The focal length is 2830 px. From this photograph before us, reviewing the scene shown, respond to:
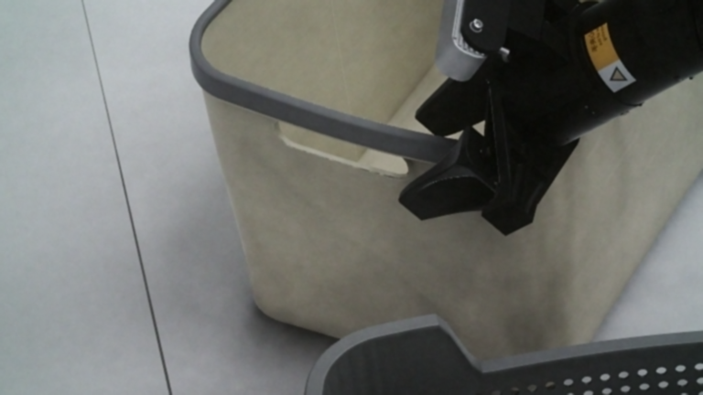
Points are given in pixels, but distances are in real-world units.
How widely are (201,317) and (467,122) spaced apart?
10.88 inches

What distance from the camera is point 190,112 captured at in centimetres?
196.3

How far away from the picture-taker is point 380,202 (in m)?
1.640

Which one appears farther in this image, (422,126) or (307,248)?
(422,126)

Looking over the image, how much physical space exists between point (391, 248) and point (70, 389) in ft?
0.757

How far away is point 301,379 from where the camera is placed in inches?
68.48

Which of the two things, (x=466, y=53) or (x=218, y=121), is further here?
(x=218, y=121)

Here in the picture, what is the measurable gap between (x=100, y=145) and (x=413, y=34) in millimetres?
228

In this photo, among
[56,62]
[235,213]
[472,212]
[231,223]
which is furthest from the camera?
[56,62]

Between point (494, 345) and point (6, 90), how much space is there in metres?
0.483

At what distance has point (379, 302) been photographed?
5.624 ft

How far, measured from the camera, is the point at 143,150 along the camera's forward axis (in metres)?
1.934

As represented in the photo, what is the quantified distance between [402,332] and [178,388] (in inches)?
12.05

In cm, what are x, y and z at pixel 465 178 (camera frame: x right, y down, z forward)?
(6.2, -1.0, 153.7)

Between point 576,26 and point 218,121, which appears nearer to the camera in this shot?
point 576,26

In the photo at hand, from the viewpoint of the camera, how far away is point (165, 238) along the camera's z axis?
6.095ft

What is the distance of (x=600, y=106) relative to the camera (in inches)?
58.69

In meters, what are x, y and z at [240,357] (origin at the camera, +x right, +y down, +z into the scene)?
(-0.069, 0.100, 1.760)

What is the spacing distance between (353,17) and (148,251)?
0.667 feet

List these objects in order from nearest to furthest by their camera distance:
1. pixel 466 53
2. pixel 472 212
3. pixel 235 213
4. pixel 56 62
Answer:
1. pixel 466 53
2. pixel 472 212
3. pixel 235 213
4. pixel 56 62

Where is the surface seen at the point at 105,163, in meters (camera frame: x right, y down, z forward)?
(-0.167, -0.023, 1.926)

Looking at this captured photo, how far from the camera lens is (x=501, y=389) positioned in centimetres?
150.6

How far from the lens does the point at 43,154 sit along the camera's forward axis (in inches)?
76.36
